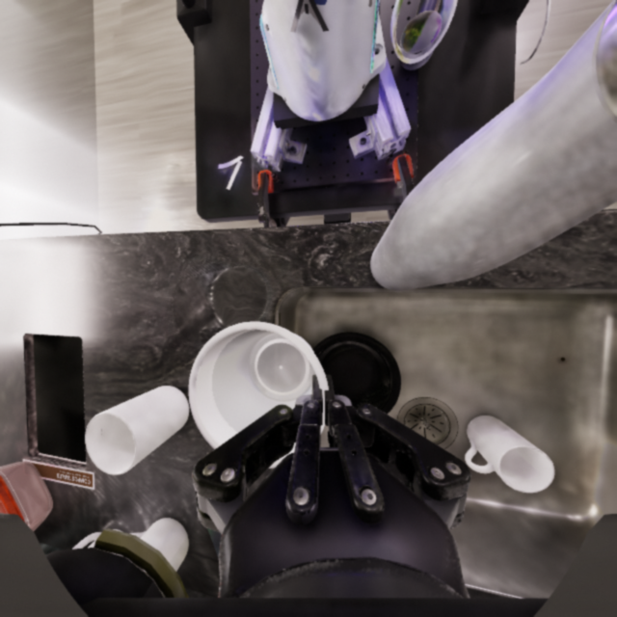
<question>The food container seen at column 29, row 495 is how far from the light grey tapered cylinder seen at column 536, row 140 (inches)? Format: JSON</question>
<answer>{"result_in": 29.4}</answer>
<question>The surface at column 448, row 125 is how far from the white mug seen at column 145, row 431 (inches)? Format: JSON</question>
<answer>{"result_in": 26.0}</answer>
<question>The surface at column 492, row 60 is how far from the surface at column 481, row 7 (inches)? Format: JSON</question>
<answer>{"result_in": 3.4}</answer>
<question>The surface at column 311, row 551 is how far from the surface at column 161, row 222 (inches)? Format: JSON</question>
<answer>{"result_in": 67.0}</answer>
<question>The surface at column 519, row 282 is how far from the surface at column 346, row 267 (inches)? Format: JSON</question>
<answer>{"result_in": 8.0}</answer>
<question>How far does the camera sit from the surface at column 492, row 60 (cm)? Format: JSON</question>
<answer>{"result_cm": 34.2}</answer>
